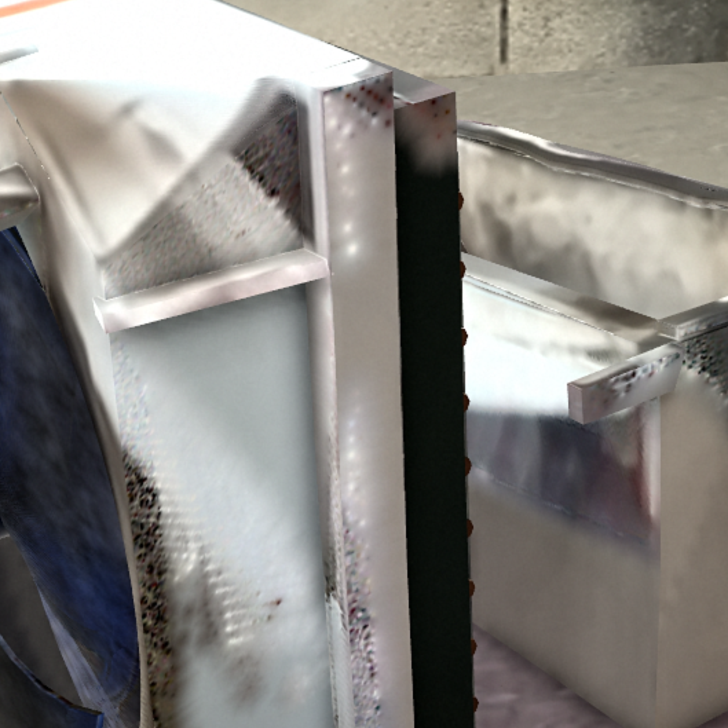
If I'm looking through this camera, how far away is the point at (x=326, y=120)?
Answer: 607 millimetres.
Tell me which of the point at (x=559, y=247) and the point at (x=269, y=240) is more distant from the lens.
Answer: The point at (x=559, y=247).
Does the gap between the lens and the point at (x=589, y=449) exceed 400 millimetres?
Answer: Yes.
Tell me if the point at (x=588, y=443) is beyond 1100 millimetres from the camera.
Answer: No.
distance from camera to the point at (x=686, y=306)?
Answer: 939 millimetres.
I'd like the distance from the camera to the point at (x=202, y=295).
Answer: 610 millimetres.
